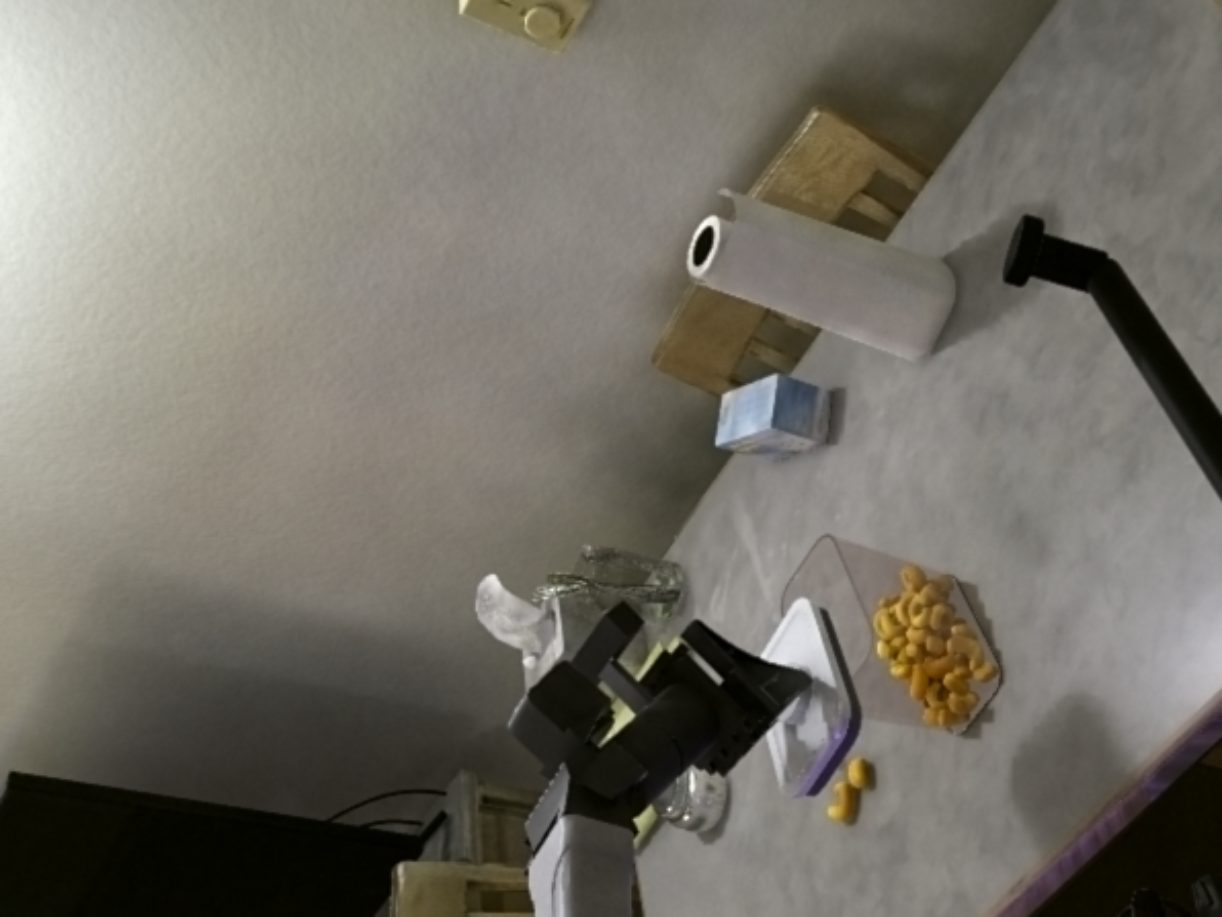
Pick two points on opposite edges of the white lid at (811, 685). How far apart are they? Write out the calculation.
Actual span ~ 16.4 cm
Opposite edges: (805, 599), (819, 793)
Apparent span = sqrt((819 - 805)**2 + (793 - 599)**2) = 195 px
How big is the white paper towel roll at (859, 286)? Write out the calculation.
Actual span ~ 28.7 cm
Opposite edges: (699, 228), (947, 318)
Apparent span = sqrt((947 - 699)**2 + (318 - 228)**2) = 264 px
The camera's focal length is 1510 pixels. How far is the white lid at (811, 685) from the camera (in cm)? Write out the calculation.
Depth = focal length * actual span / apparent span = 1510 * 16.4 / 195 = 127.0 cm
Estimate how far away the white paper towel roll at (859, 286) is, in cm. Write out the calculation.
Depth = focal length * actual span / apparent span = 1510 * 28.7 / 264 = 164.2 cm
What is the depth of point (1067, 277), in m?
0.818
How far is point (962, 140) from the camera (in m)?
1.700
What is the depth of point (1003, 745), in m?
1.348
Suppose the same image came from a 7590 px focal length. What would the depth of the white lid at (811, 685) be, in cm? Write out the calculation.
Depth = focal length * actual span / apparent span = 7590 * 16.4 / 195 = 638.3 cm
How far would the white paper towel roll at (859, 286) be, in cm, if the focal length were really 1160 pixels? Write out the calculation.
Depth = focal length * actual span / apparent span = 1160 * 28.7 / 264 = 126.1 cm
